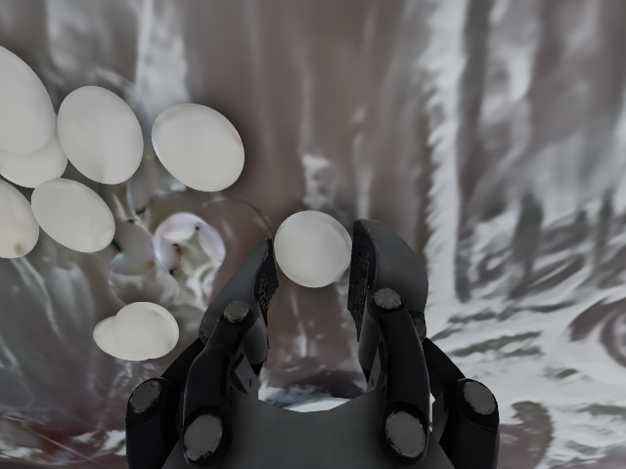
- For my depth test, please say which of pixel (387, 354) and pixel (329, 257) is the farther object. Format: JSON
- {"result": "pixel (329, 257)"}
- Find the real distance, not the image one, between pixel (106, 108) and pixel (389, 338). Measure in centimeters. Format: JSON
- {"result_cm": 14.4}
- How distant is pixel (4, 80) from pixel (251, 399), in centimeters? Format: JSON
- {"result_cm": 15.7}
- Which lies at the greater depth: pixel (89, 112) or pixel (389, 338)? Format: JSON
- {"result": "pixel (89, 112)"}
